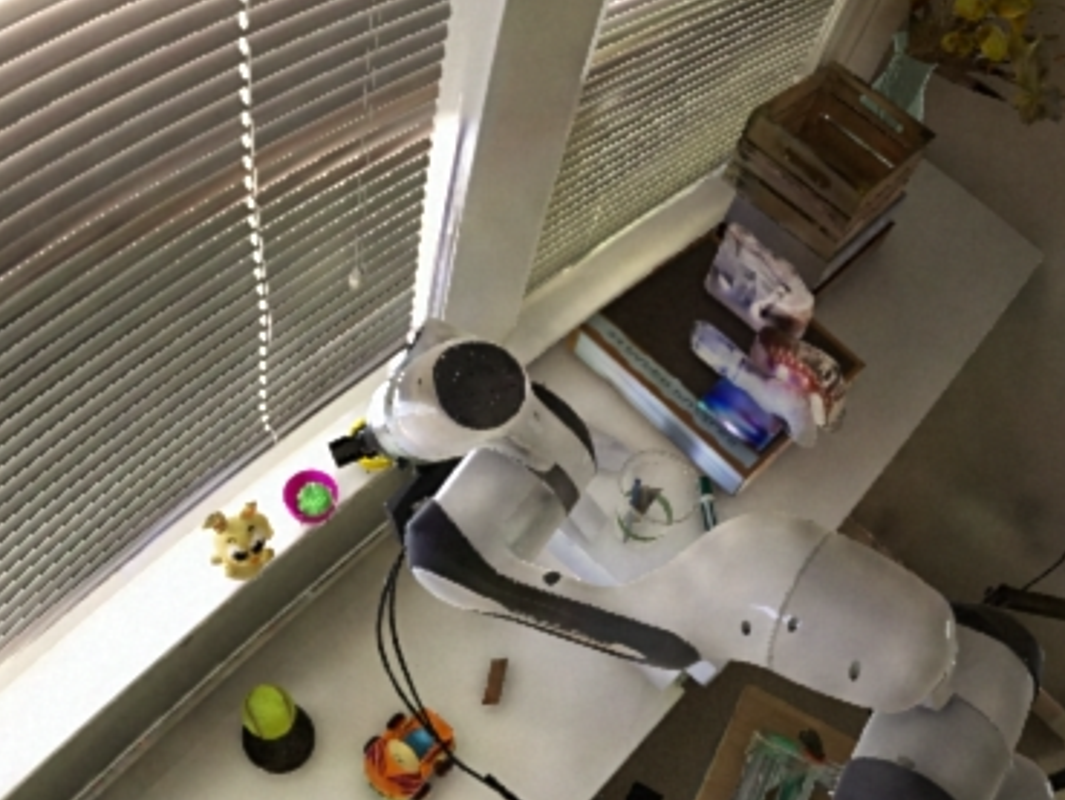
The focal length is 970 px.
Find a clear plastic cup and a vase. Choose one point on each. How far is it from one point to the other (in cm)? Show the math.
Clear plastic cup: pixel (642, 529), depth ≈ 109.0 cm
Vase: pixel (907, 79), depth ≈ 148.8 cm
Offset across the image ≈ 89.6 cm
Depth offset = 148.8 − 109.0 = 39.8 cm
Straight-line distance = √(offset across the image² + depth offset²) = √(89.6² + 39.8²) = 98.0 cm
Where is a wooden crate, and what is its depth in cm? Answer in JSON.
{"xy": [789, 125], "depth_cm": 135.8}
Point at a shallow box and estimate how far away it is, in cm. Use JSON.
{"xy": [627, 330], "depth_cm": 123.6}
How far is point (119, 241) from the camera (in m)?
0.530
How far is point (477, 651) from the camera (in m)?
1.266
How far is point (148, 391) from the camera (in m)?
0.661
